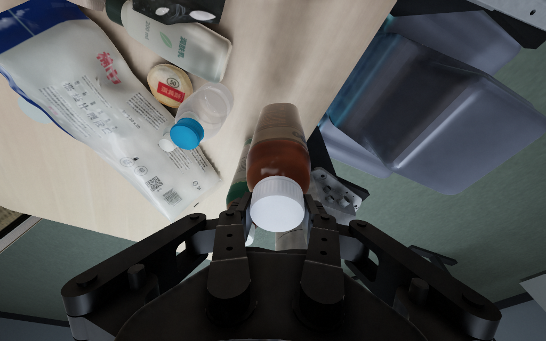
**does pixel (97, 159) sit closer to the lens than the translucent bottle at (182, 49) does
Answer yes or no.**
no

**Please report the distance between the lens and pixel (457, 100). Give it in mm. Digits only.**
319

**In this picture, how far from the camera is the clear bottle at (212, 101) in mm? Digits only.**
267

